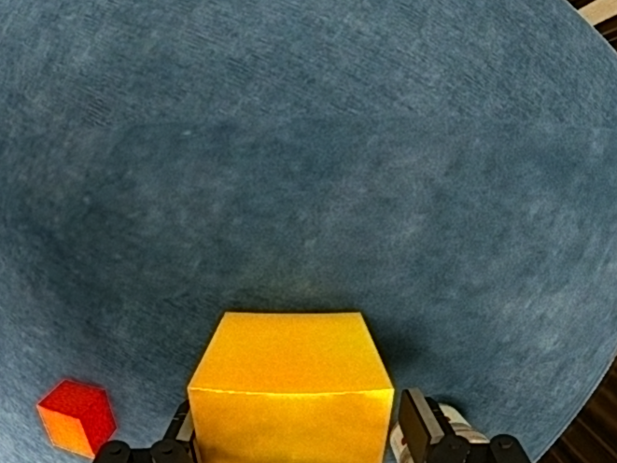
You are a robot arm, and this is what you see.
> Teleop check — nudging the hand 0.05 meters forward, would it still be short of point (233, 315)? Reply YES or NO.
NO.
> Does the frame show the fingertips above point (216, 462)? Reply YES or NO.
YES.
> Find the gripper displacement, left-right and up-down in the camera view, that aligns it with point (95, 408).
0.128 meters to the left, then 0.035 meters down.
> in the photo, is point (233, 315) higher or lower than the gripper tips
Higher.
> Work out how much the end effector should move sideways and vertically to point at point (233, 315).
0.037 meters to the left, then 0.036 meters up.
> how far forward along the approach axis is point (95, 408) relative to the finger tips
0.013 meters.
